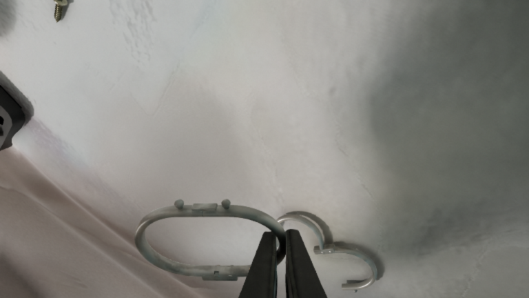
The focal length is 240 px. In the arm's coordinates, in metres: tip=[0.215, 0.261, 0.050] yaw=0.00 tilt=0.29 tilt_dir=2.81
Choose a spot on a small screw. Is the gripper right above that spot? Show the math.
Small screw: at (60, 10)
Spot straight below the gripper: (307, 159)
Error right in the picture ≈ -0.161 m
Error up in the picture ≈ 0.091 m
Picture right, in the arm's axes = (cos(yaw), sin(yaw)) = (cos(0.00), sin(0.00)) = (1.000, 0.000)
Picture up, in the arm's axes = (-sin(yaw), cos(yaw)) = (0.000, 1.000)
Move = error right × picture right + error up × picture up = -0.161 × (1.000, 0.000) + 0.091 × (0.000, 1.000) = (-0.161, 0.091) m
New position = tip + move = (0.215, 0.261) + (-0.161, 0.091) = (0.054, 0.352) m
Length of the move = √((-0.161)² + 0.091²) = 0.185 m
Lined up (within 0.02 m)? 0.185 ≥ 0.02, so no
